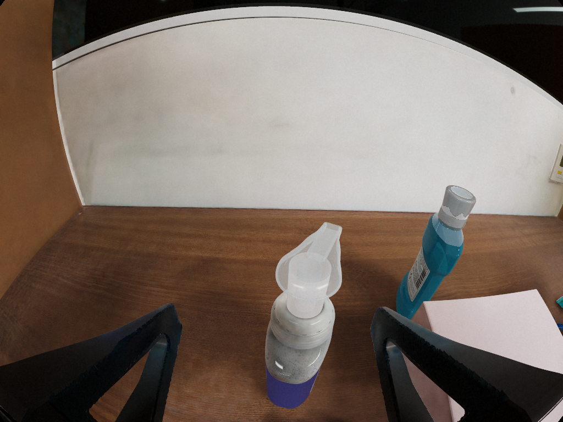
farther of the pump soap bottle at pixel column 296, row 386 and the teal mouthwash bottle at pixel column 415, row 287: the teal mouthwash bottle
measured depth of the spot at column 290, row 332: 13.1 cm
depth order the spot at column 486, row 326 vs the spot at column 332, row 150 - farther: the spot at column 332, row 150
depth of the spot at column 374, row 194: 46.1 cm
lens-to-spot at column 409, row 73 distance: 33.1 cm
